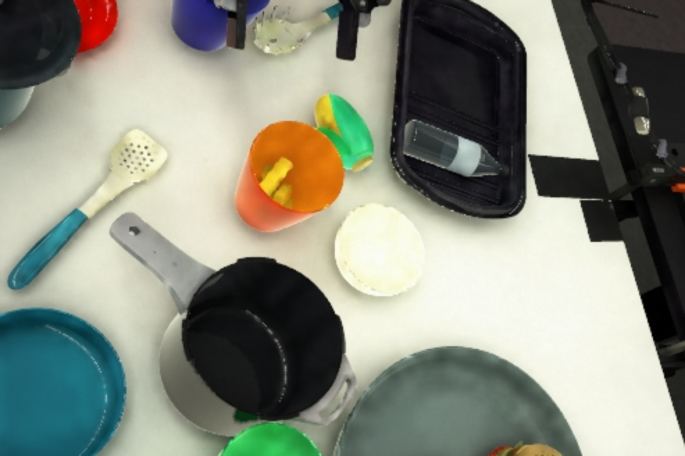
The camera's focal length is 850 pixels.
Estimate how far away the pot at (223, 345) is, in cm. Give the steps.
Physical size ≈ 11.6 cm
Edge pixels: (162, 341), (318, 286)
Apparent size = sqrt((318 - 162)^2 + (341 - 286)^2) = 165 px
Distance from the camera = focal length * physical size / apparent size = 850 * 11.6 / 165 = 59.8 cm
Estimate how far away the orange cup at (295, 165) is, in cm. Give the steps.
Physical size ≈ 8.9 cm
Edge pixels: (274, 230), (309, 125)
Apparent size = sqrt((309 - 274)^2 + (230 - 125)^2) = 111 px
Distance from the camera = focal length * physical size / apparent size = 850 * 8.9 / 111 = 68.2 cm
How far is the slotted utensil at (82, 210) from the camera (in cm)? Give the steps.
Physical size ≈ 16.1 cm
Edge pixels: (8, 286), (153, 140)
Apparent size = sqrt((153 - 8)^2 + (286 - 140)^2) = 206 px
Distance from the camera = focal length * physical size / apparent size = 850 * 16.1 / 206 = 66.4 cm
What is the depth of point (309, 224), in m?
0.741
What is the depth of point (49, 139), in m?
0.647
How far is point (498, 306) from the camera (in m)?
0.820
